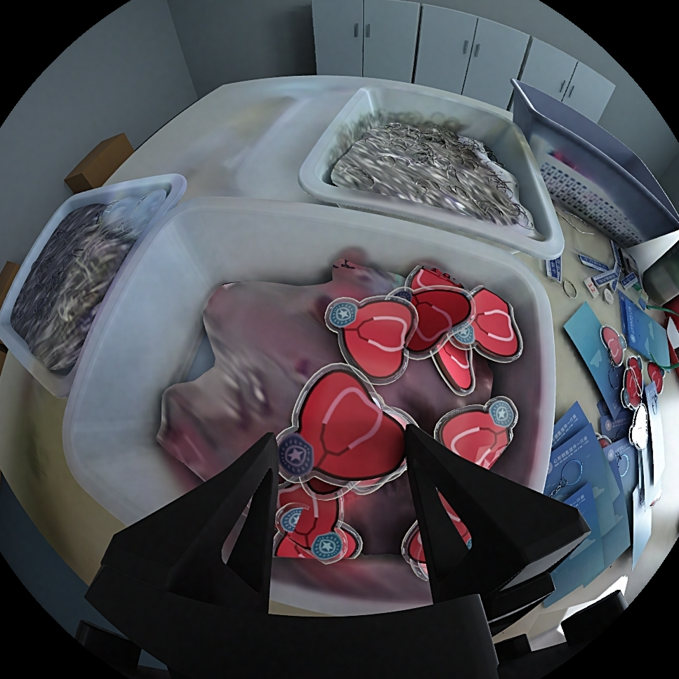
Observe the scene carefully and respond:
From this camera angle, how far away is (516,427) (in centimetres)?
14.0

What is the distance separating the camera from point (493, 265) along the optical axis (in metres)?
0.170

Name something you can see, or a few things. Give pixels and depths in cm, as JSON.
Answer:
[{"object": "loose red heart", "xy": [329, 409], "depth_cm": 11.3}, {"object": "grey basket", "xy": [558, 133], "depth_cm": 20.6}]

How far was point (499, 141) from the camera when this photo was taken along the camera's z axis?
11.41 inches

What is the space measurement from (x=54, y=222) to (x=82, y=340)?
0.317 m

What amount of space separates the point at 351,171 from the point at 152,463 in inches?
11.67

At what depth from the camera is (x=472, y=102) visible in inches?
18.76

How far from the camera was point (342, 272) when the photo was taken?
0.200 metres

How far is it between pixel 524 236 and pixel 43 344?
1.481 ft

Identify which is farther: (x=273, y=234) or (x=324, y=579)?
(x=273, y=234)

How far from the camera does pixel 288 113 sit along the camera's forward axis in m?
0.419

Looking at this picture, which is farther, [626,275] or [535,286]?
[626,275]

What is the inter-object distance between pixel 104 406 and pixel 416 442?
0.712ft

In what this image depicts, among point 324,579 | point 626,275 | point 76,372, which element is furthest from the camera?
point 626,275

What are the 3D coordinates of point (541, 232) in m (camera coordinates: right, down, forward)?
(0.191, -0.101, 0.196)

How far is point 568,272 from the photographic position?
0.267m

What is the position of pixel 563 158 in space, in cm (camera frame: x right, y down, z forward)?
(32.5, -26.1, 23.7)

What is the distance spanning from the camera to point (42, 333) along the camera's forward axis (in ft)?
0.513
